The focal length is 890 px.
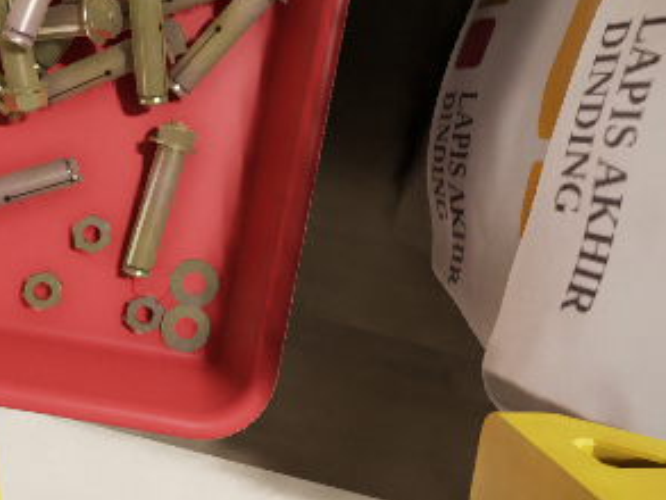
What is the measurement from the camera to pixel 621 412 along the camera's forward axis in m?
0.23

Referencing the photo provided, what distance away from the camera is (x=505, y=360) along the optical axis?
0.27 meters

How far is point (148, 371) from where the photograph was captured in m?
0.33

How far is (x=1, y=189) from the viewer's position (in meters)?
0.31

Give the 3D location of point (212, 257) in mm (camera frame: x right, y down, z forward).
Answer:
(-47, 3, 342)

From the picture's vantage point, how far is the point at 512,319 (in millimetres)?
273

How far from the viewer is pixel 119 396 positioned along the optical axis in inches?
12.29

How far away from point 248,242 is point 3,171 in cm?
9.8

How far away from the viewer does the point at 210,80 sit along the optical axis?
33.4cm

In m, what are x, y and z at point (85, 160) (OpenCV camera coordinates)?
(-0.095, -0.034, 0.329)

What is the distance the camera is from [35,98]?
11.82 inches

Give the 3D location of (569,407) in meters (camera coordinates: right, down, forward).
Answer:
(0.059, 0.040, 0.242)

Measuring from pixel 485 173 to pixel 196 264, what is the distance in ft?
0.41

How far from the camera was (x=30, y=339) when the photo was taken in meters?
0.33

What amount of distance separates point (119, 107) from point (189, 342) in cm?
9.4
